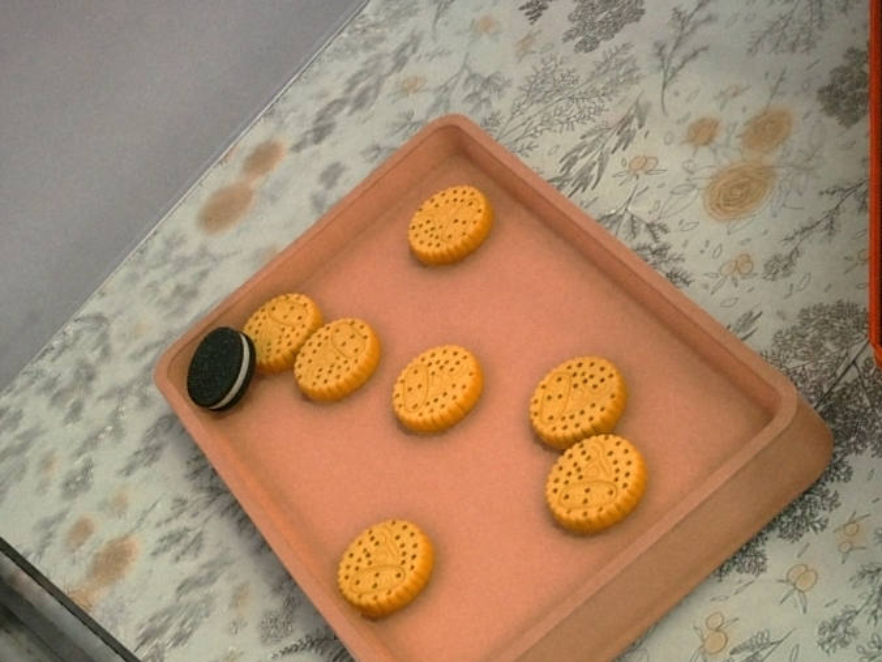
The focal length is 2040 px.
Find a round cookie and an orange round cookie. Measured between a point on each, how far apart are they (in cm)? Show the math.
Round cookie: pixel (395, 566), depth ≈ 96.8 cm
Orange round cookie: pixel (568, 392), depth ≈ 98.4 cm
Difference in the image plane ≈ 11.6 cm
Depth difference = 98.4 - 96.8 = 1.6 cm
Straight-line distance = √(difference in the image plane² + depth difference²) = √(11.6² + 1.6²) = 11.7 cm
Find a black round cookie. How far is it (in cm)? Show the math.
Location: (232, 366)
Opposite edges: (205, 408), (237, 330)
Size in the image = √((237 - 205)² + (408 - 330)²) = 84 px
Physical size ≈ 4.6 cm
Depth = focal length · physical size / size in the image = 2040 · 4.6 / 84 = 111.7 cm
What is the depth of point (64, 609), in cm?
112.9
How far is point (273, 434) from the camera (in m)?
1.085
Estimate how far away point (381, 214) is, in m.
1.150
